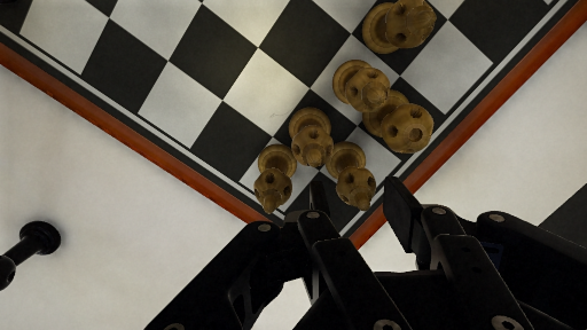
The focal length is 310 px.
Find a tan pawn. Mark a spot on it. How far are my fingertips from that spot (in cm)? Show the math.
Where the fingertips would meet: at (352, 194), depth ≈ 16.6 cm
Tan pawn: at (344, 163), depth ≈ 19.2 cm
Forward = object depth − fingertip depth = 19.2 − 16.6 = 2.6 cm
Right of the fingertips ≈ 0.0 cm
Down from the fingertips ≈ -1.7 cm
Distance = √(forward² + right² + down²) = √(2.6² + 0.0² + (-1.7)²) = 3.1 cm
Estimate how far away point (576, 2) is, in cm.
17.8
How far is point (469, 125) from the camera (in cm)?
20.3
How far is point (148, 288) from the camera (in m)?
0.269
